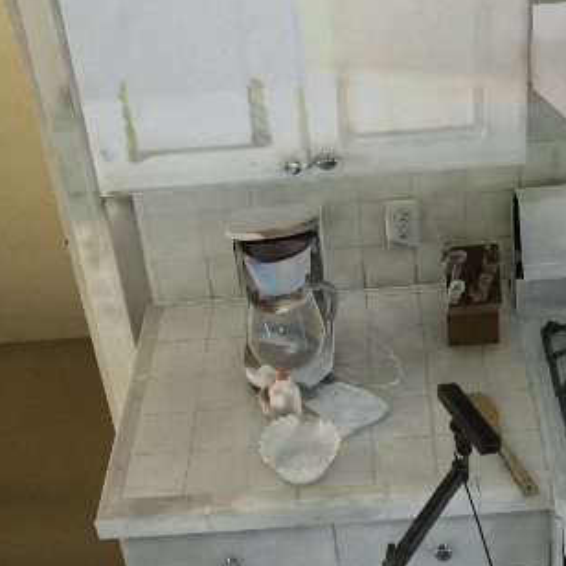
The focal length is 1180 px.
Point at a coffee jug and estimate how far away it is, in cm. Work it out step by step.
Pixel: (293, 328)
Edge pixels: (248, 325), (322, 325)
Span in pixels = 322 - 248 = 74 px
Real span ≈ 14.1 cm
Distance = focal length * real span / span in pixels = 1180 * 14.1 / 74 = 224.8 cm
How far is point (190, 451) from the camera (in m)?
2.158
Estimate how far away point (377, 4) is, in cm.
188.0
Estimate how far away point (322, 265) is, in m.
2.235
